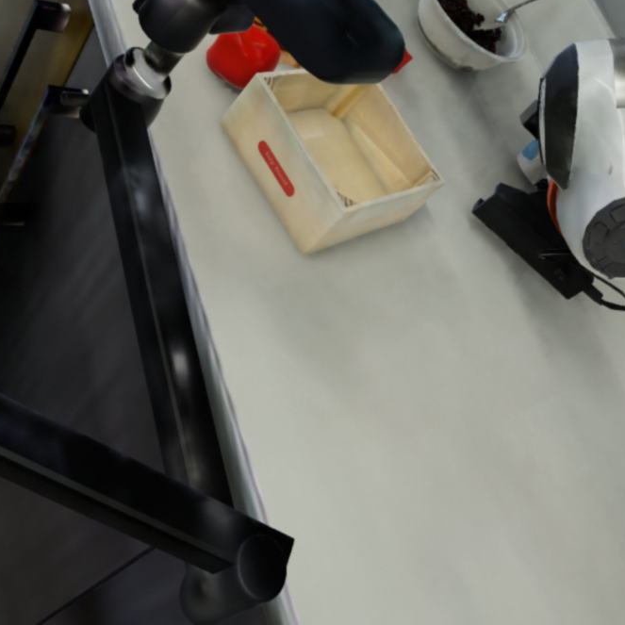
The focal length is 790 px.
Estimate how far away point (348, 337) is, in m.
0.62
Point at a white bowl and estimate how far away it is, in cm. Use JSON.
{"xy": [468, 58], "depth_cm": 90.3}
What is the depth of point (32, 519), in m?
0.86
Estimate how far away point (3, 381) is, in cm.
91.9
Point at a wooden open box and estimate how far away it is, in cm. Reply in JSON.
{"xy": [384, 175], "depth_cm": 73.0}
